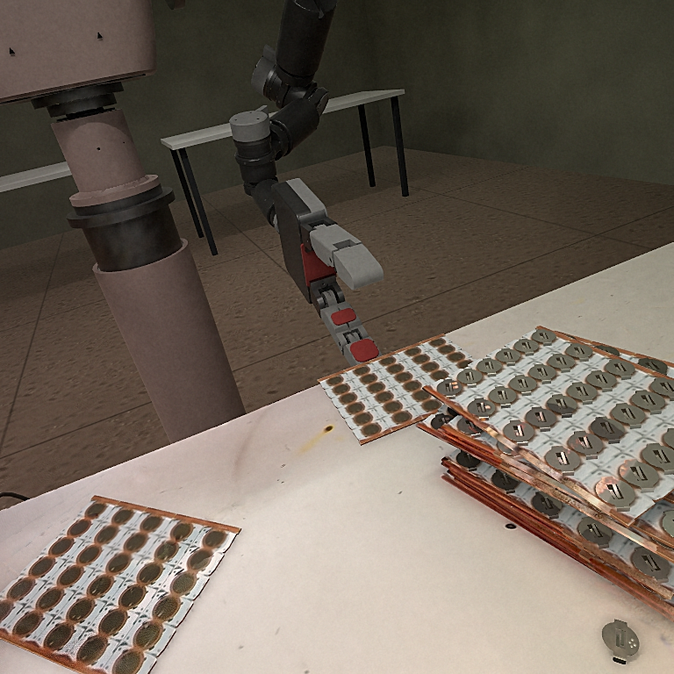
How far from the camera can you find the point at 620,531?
252 mm

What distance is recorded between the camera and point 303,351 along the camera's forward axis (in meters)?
2.163

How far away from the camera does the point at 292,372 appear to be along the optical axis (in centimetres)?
203.0

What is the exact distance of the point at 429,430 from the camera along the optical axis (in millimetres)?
350

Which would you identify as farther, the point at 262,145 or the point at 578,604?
the point at 262,145

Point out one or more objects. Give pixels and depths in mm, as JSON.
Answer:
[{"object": "filled board", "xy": [623, 448], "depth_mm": 276}]

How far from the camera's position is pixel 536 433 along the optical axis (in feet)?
0.976

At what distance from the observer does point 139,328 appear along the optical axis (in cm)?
81.8

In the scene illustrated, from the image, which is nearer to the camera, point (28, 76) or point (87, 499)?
point (87, 499)

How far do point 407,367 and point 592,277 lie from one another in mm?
282

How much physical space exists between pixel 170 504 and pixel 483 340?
34.8 cm

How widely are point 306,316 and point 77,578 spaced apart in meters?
2.110

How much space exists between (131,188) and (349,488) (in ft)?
1.881

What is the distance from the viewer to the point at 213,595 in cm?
33.4

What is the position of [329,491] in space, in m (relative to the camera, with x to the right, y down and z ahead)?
(-0.006, 0.121, 0.396)

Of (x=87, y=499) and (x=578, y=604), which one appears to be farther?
(x=87, y=499)

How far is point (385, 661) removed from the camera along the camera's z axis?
27.9 cm

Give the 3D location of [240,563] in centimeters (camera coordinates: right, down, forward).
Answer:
(-6.7, 15.8, 35.2)
